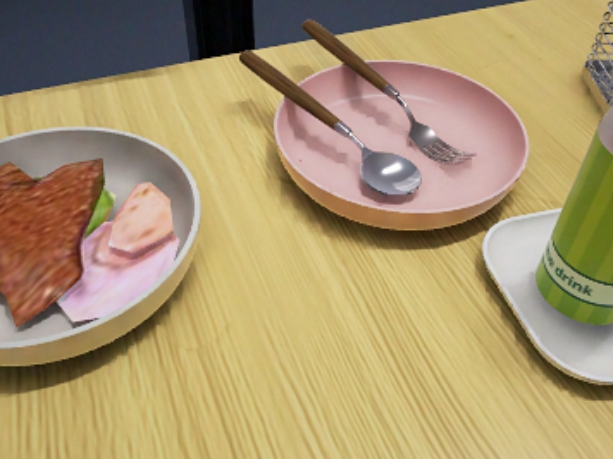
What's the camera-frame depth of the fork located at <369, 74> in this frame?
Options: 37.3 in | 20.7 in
20.7 in
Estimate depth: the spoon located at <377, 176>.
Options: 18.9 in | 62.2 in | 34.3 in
18.9 in
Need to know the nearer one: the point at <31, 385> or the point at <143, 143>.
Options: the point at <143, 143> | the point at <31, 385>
the point at <31, 385>
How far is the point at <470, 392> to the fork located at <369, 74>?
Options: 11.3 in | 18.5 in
11.3 in
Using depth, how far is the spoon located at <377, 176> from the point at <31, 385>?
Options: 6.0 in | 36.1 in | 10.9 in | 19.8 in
10.9 in
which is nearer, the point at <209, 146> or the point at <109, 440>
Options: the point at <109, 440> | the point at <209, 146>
the point at <109, 440>
